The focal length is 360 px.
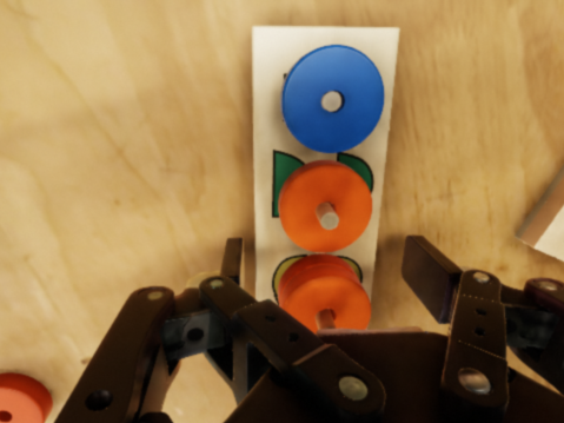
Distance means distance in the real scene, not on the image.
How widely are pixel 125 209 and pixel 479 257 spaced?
169 millimetres

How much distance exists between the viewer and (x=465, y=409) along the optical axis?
6.9 cm

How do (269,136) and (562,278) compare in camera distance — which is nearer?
(269,136)

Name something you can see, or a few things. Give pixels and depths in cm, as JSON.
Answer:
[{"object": "blue ring", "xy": [344, 64], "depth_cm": 12.3}, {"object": "orange ring", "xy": [358, 212], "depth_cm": 14.1}]

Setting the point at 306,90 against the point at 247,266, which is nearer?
the point at 306,90

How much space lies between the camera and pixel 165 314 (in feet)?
0.34

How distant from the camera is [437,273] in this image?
0.450ft

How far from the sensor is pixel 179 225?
0.16 m

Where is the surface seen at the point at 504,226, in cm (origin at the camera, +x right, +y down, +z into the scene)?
(10.7, 0.7, 17.6)

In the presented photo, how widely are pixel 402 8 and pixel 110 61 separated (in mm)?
113

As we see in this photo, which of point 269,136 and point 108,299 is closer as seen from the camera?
point 269,136

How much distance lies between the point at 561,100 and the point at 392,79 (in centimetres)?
8.1

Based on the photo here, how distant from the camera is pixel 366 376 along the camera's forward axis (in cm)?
7.3

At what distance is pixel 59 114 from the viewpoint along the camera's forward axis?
0.14m

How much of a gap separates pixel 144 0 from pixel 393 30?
0.298 ft

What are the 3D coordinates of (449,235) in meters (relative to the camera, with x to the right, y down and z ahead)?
(0.080, 0.011, 0.174)

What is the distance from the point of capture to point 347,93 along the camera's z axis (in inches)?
4.96

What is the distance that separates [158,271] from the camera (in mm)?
167
